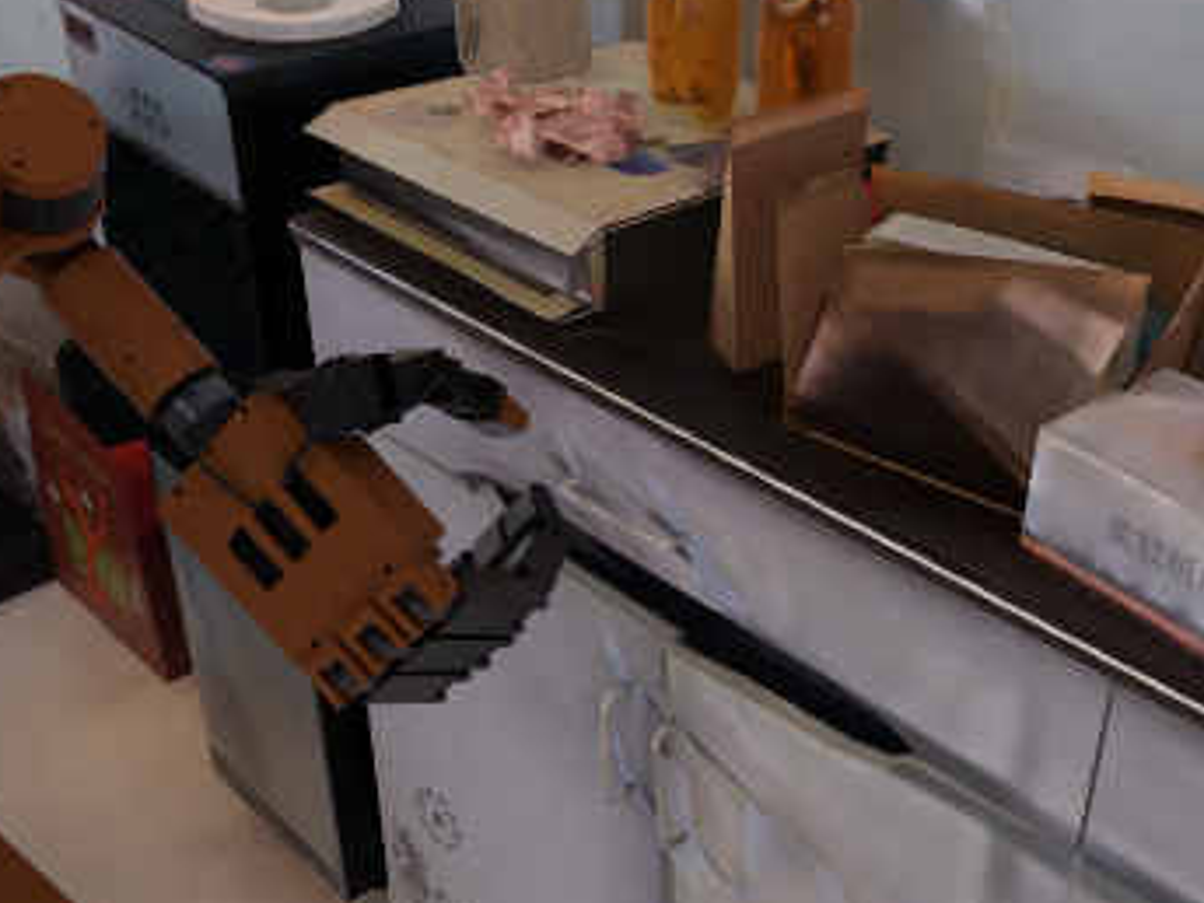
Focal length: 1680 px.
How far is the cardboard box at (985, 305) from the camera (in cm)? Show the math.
Physical span ≈ 18.6 cm
Opposite edges: (946, 489), (1011, 189)
Span in the image = √((1011 − 946)² + (489 − 189)²) = 307 px
Depth = focal length × physical span / span in the image = 1680 × 18.6 / 307 = 101.8 cm
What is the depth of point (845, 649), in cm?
102.6
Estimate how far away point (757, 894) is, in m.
1.19
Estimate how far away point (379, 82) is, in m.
1.42
